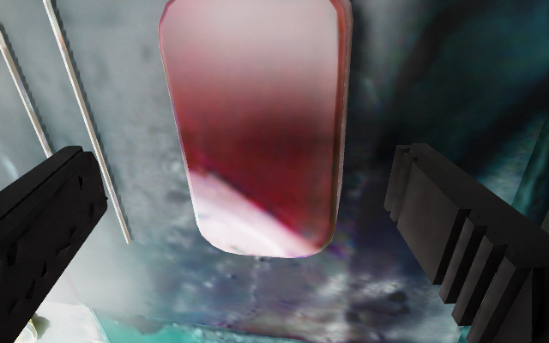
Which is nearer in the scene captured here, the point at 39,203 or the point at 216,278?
the point at 39,203

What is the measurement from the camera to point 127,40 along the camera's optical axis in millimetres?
114

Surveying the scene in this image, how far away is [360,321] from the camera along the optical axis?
0.163 meters

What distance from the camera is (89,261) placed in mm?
181

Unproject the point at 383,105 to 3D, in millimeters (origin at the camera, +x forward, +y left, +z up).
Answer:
(108, -37, 22)

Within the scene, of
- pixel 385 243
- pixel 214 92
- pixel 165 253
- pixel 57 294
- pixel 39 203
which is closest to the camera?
pixel 39 203

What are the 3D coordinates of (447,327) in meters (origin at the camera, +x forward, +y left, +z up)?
(0.153, -0.083, -0.074)

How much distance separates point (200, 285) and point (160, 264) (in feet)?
0.079

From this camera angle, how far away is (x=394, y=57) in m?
0.100

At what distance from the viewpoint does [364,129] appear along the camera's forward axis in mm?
113

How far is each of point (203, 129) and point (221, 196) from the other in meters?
0.022

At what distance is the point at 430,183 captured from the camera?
0.056 meters

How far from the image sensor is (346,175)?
0.405 feet

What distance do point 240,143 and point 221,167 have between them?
1.0 centimetres

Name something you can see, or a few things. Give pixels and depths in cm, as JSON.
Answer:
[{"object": "white cable tie", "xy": [96, 147], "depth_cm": 13.6}, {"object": "red rounded block", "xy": [262, 185], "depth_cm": 9.3}]

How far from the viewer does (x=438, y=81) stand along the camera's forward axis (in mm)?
101

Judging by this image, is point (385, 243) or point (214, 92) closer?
point (214, 92)

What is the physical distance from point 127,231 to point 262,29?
129 millimetres
